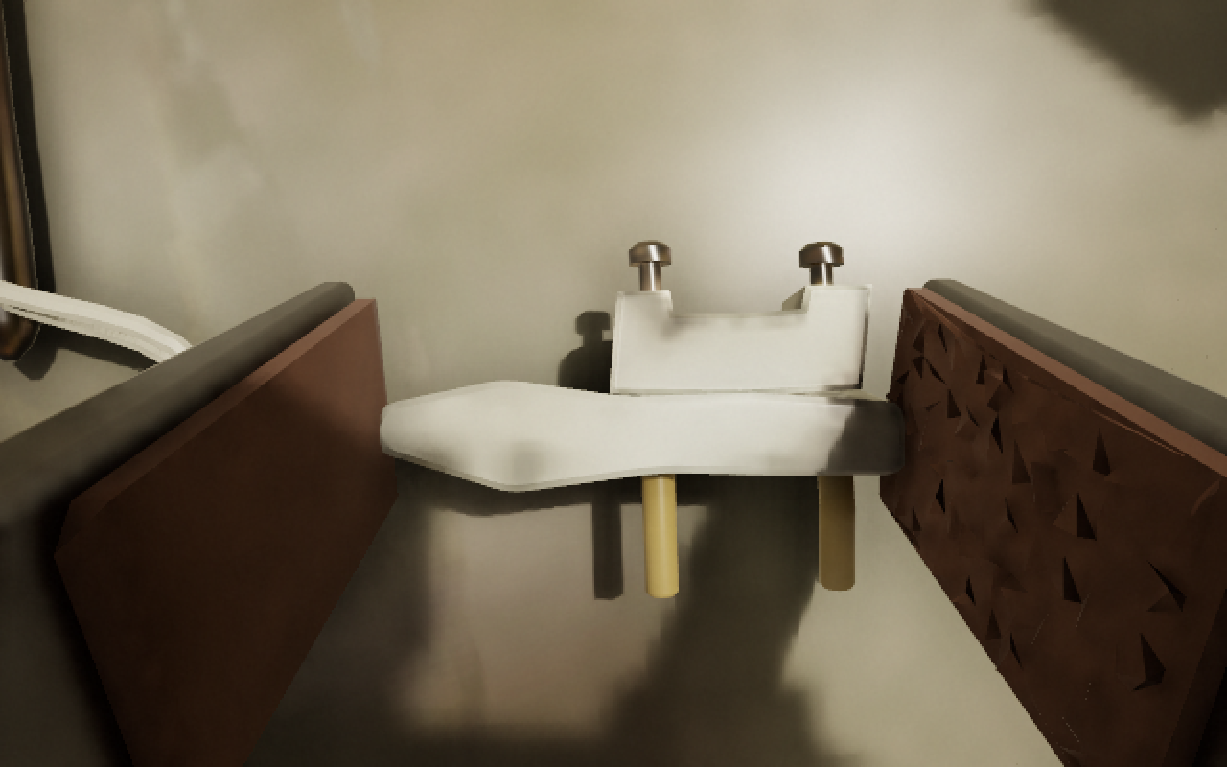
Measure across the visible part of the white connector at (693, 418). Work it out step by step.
Physical size ≈ 5.6 cm
Endpoints: (381, 418), (902, 418)
Size in pixels = 902 - 381 = 521 px
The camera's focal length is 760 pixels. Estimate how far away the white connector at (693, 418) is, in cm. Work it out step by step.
Distance = focal length × physical size / size in pixels = 760 × 5.6 / 521 = 8.2 cm
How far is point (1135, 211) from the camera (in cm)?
10.9
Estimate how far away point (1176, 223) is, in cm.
10.9
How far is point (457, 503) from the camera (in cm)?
10.9
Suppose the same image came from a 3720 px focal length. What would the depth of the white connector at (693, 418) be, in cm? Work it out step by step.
Distance = focal length × physical size / size in pixels = 3720 × 5.6 / 521 = 40.0 cm
